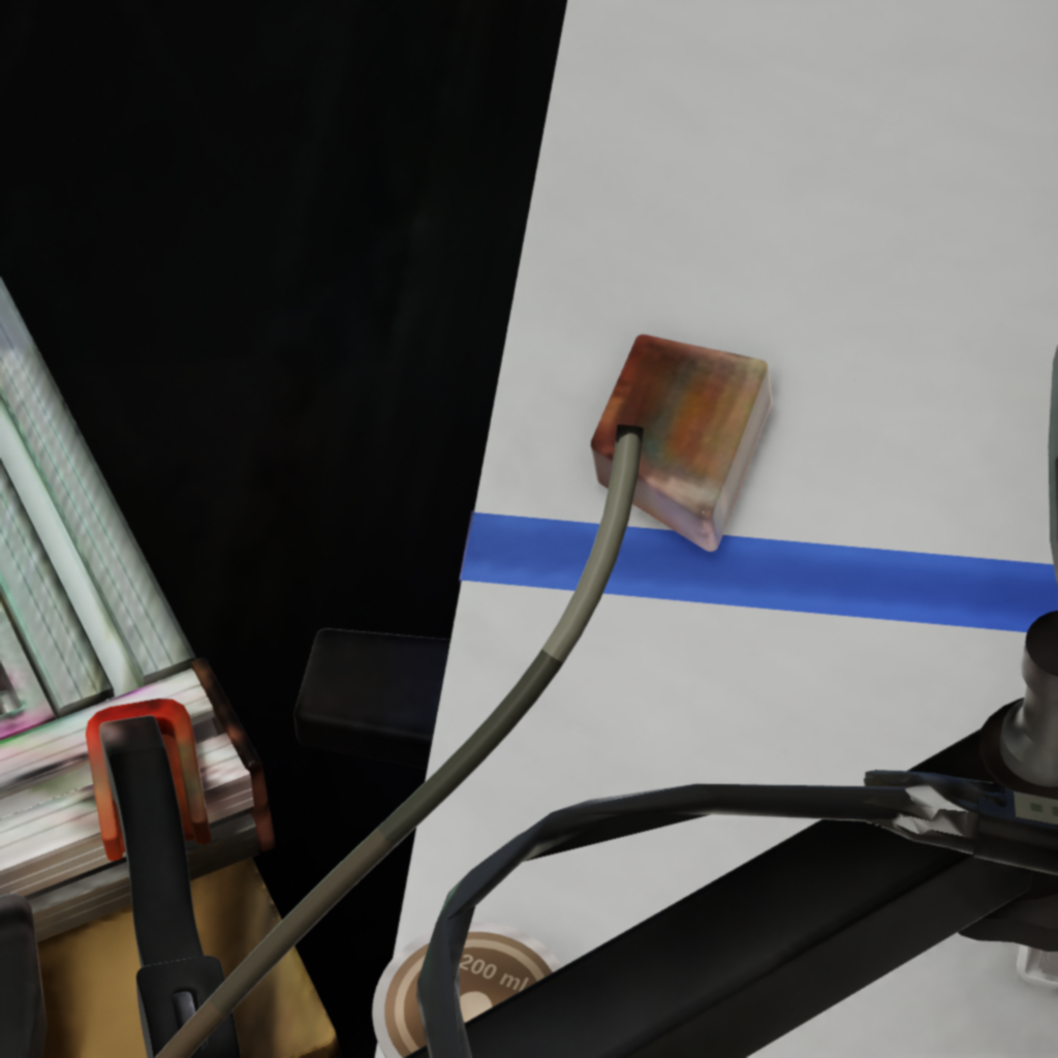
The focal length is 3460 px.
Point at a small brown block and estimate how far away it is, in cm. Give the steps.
Location: (698, 461)
Opposite edges: (606, 406), (751, 461)
Span in the image = √((751 − 606)² + (461 − 406)²) = 155 px
Physical span ≈ 4.2 cm
Distance = focal length × physical span / span in the image = 3460 × 4.2 / 155 = 93.8 cm
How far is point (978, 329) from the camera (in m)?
0.96
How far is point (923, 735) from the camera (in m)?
0.87
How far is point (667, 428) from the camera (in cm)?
92.1
